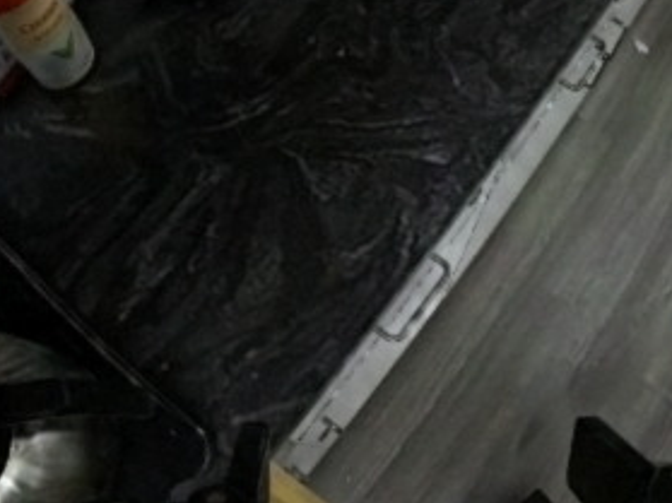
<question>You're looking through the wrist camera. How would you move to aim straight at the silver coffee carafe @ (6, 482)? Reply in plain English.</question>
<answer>238mm left and 123mm down.</answer>
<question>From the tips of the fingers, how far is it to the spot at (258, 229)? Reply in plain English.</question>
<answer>The spot at (258, 229) is 383mm away.</answer>
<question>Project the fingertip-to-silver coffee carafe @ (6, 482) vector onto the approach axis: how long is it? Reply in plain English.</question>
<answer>169mm or so.</answer>
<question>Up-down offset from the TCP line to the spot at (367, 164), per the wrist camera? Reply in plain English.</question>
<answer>Estimate: 81mm up.</answer>
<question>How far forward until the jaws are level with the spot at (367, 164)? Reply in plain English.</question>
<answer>Roughly 394mm ahead of the tips.</answer>
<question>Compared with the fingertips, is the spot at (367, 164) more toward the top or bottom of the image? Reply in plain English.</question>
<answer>The spot at (367, 164) is nearer the top of the image than the fingertips.</answer>
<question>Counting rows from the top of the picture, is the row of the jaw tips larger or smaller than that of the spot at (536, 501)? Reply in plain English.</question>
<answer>The row number is smaller for the jaw tips.</answer>
